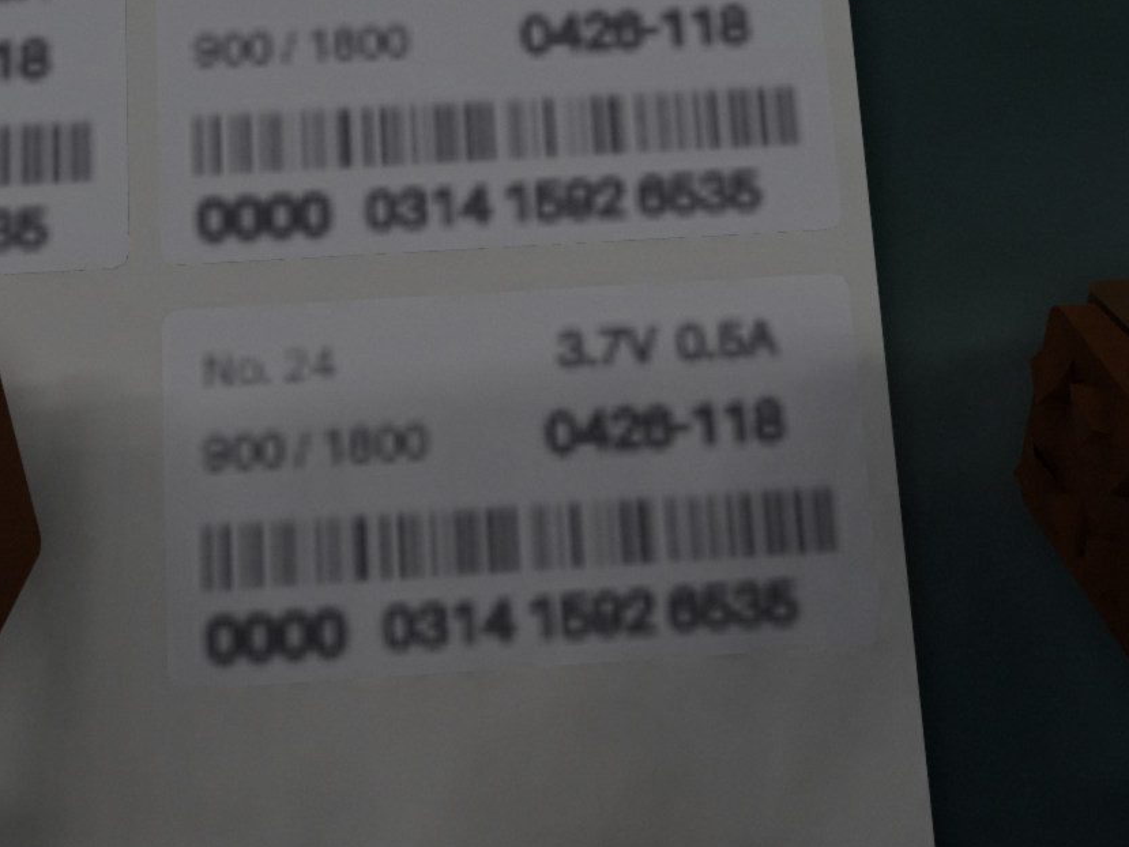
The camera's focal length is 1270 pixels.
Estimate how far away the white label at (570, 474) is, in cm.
8.1
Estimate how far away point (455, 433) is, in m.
0.082
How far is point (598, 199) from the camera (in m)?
0.084
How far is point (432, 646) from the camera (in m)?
0.080
